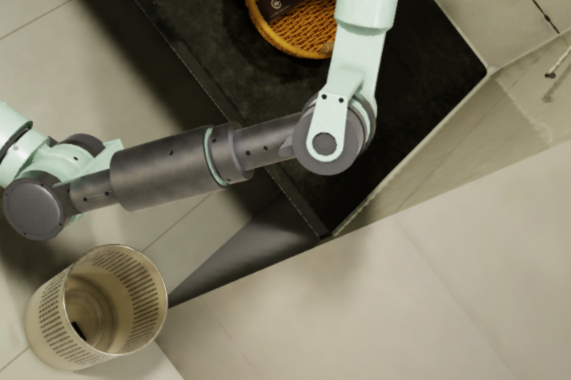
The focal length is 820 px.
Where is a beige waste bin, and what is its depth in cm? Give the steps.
Pixel: (116, 322)
Opposite edges: (64, 269), (128, 354)
Span in the image = sqrt((128 - 64)**2 + (354 - 269)**2) = 106 px
Real span ~ 21.3 cm
Distance from the camera = focal length * real span / span in the image = 820 * 21.3 / 106 = 164.8 cm
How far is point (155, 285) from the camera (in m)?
1.616
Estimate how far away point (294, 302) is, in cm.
136.5
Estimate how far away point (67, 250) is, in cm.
183.3
